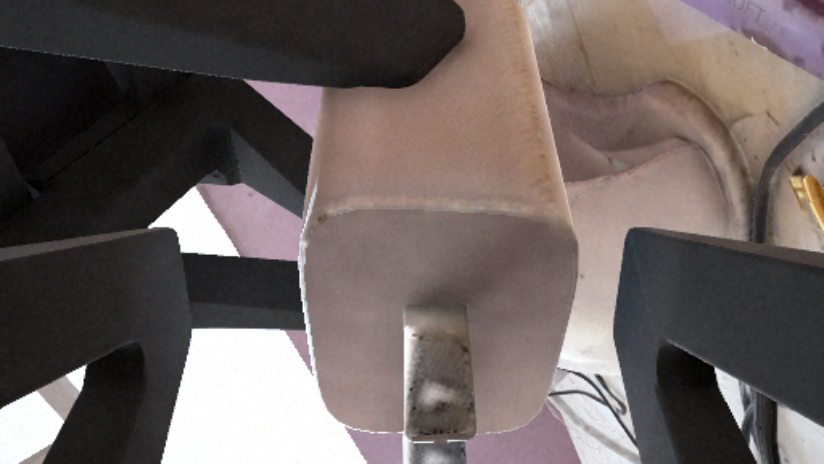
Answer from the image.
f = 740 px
What's the left-right and up-down distance between where the gripper is pointing and the point at x=819, y=29? Don't use digits. right: eleven centimetres, then up: one centimetre
What's the left-right and up-down distance between where the gripper is pointing and the point at x=564, y=363? Don't use digits. right: seven centimetres, then down: seventeen centimetres
How far forward, along the gripper's axis, is the point at x=819, y=29 from the tips of the jaws? Don't use digits. twelve centimetres
Which way must you shift to be aligned with the point at x=55, y=123: left or right? left
Is the point at x=55, y=123 still farther away than 4 centimetres along the line the tool tip is pointing? True or false? true
What is the forward (approach-axis) distance from the jaw tips to the point at x=564, y=363? Don't use digits. twenty-two centimetres
